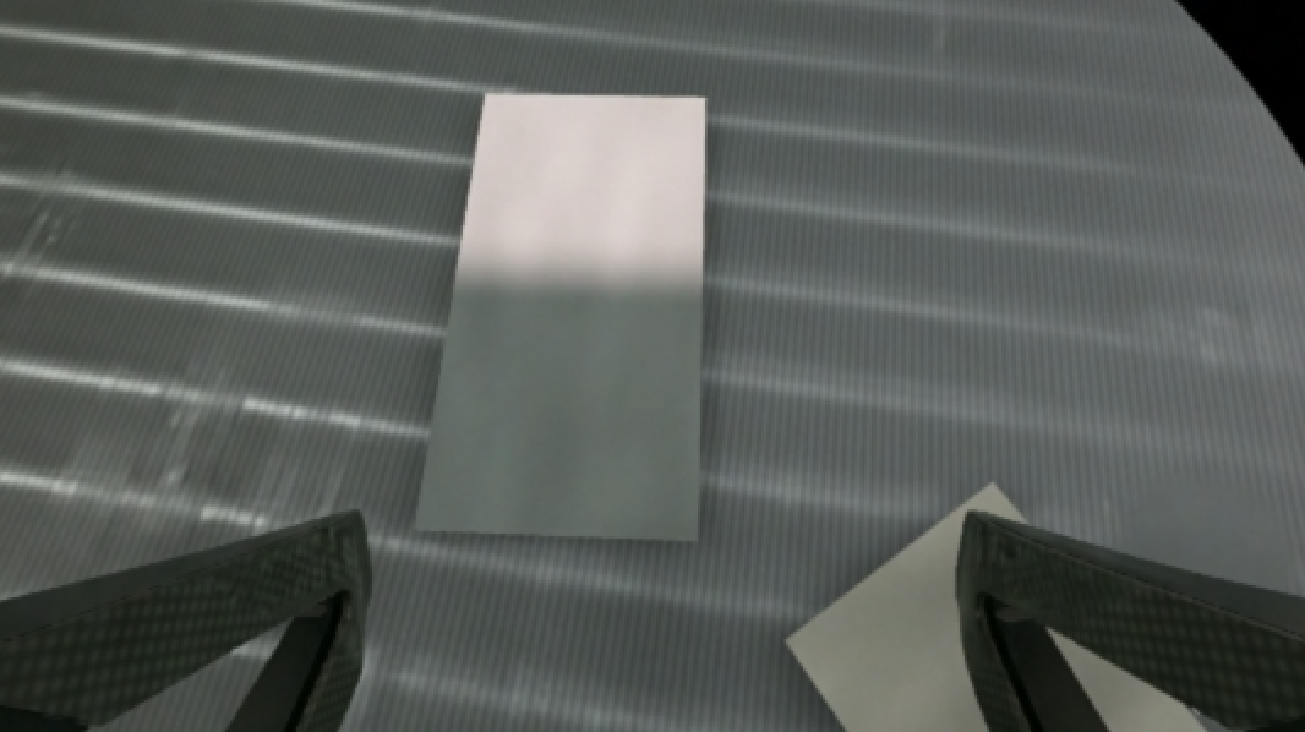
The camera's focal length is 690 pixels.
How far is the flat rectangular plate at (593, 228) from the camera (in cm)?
14.8
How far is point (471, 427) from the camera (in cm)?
13.9
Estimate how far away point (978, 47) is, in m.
0.177
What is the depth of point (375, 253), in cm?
15.9
